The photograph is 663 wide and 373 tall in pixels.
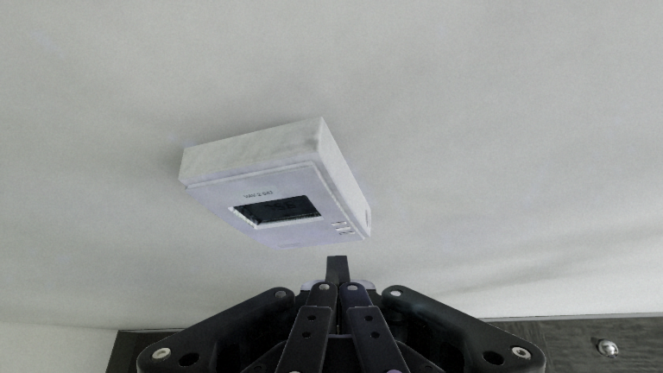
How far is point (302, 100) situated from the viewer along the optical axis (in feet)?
0.45

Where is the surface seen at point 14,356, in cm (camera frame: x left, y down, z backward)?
(106.4, 56.9, -102.7)

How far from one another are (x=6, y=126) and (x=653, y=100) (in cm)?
30.8

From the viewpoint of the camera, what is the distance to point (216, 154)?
0.16 m

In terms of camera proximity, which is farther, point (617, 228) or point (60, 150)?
point (617, 228)

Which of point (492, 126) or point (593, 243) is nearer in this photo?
point (492, 126)

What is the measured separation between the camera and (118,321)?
102.4 centimetres

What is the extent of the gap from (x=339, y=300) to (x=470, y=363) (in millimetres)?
57

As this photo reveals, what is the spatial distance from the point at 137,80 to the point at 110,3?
3.3 centimetres

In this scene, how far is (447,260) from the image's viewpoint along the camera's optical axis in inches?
14.59

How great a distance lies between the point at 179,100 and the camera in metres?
0.14

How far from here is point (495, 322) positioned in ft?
3.32

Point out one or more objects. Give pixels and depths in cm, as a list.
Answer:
- thermostat [305,192]: 16.3 cm

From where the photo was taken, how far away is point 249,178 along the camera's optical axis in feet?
0.51

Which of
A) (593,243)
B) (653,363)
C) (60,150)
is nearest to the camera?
(60,150)

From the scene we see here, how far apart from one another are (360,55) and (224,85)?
5.8 centimetres

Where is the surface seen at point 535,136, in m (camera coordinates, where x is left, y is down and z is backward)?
(-0.107, -0.026, -0.161)

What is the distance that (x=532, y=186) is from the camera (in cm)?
20.8
